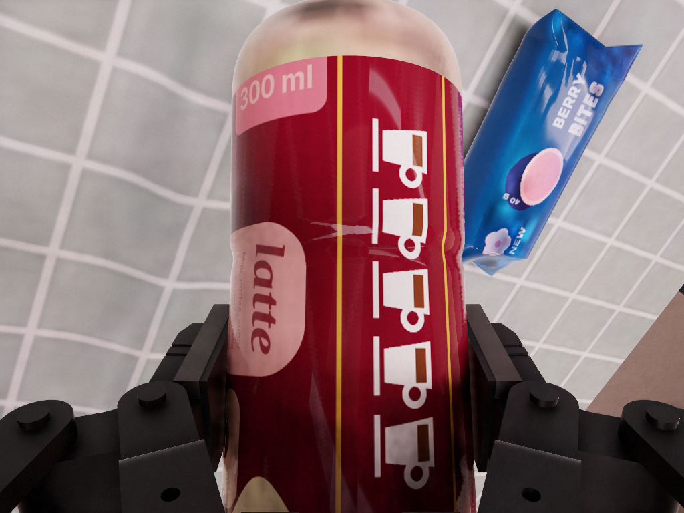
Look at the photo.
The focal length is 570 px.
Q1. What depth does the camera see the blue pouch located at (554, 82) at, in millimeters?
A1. Approx. 221mm

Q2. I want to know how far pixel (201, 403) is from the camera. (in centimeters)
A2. Approx. 11.1cm

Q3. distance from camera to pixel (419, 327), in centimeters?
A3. Approx. 10.8cm

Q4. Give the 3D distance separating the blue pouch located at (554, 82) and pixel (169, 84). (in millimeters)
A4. Approx. 144mm

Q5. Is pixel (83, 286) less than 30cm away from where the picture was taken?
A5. Yes

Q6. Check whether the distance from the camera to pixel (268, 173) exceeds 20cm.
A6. No

